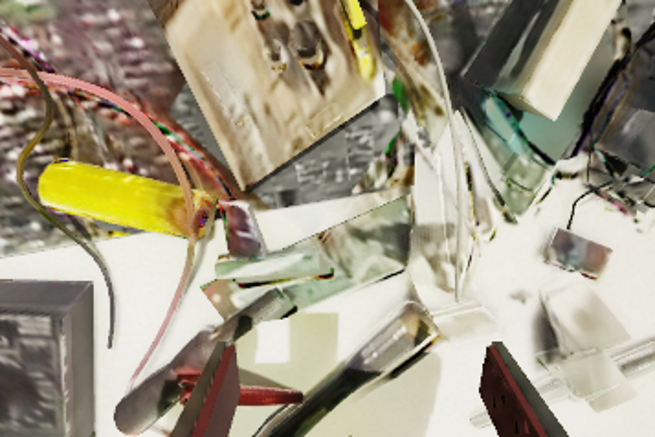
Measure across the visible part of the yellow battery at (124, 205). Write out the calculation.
Actual size ≈ 2.1 cm
Edges: (120, 223), (132, 174)
Apparent size = √((132 − 120)² + (223 − 174)²) = 50 px
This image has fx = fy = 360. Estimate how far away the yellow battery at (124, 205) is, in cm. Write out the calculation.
Distance = focal length × actual size / apparent size = 360 × 2.1 / 50 = 15.1 cm
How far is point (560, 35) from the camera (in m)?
0.13
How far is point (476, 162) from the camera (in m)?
0.17
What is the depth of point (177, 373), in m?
0.18
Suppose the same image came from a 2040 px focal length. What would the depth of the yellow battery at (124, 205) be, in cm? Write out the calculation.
Distance = focal length × actual size / apparent size = 2040 × 2.1 / 50 = 85.7 cm
